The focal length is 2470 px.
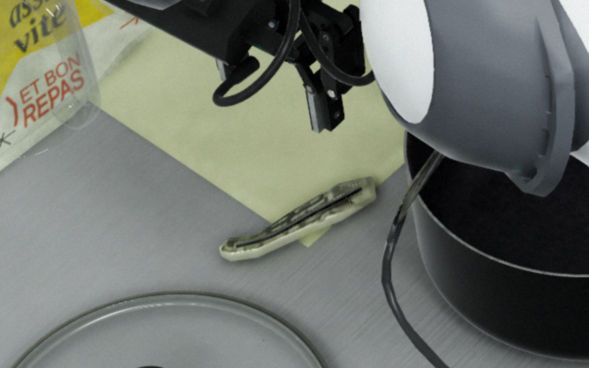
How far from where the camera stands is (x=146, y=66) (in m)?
1.835

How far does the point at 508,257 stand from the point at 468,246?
128 millimetres

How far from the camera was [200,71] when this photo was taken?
1.825 metres

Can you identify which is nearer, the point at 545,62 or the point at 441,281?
the point at 545,62

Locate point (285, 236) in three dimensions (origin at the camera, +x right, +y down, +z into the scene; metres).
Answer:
(-0.006, 0.036, 1.695)

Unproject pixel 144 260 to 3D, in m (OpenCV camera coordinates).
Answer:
(-0.104, 0.053, 1.708)

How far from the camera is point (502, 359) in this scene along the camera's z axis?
5.288 ft

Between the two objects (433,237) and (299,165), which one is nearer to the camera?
(433,237)

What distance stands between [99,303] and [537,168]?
0.849 m

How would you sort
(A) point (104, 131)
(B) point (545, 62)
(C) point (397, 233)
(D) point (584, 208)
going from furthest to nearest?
(A) point (104, 131), (D) point (584, 208), (C) point (397, 233), (B) point (545, 62)

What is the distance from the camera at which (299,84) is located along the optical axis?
1803mm

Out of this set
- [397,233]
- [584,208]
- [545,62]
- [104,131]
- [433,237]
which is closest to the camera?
[545,62]

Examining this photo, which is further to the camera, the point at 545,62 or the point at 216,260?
the point at 216,260

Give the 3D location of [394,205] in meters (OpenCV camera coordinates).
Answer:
(0.069, 0.015, 1.715)

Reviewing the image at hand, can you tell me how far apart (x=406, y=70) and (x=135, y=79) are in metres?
0.967

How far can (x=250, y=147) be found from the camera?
69.50 inches

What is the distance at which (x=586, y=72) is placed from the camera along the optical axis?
84.9 cm

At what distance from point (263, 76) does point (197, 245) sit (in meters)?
0.428

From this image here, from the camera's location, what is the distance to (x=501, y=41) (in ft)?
2.782

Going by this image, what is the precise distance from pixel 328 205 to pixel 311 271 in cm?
5.2

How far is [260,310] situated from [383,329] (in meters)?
0.083

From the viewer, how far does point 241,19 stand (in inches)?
52.42

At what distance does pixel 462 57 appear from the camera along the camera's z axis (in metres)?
0.854
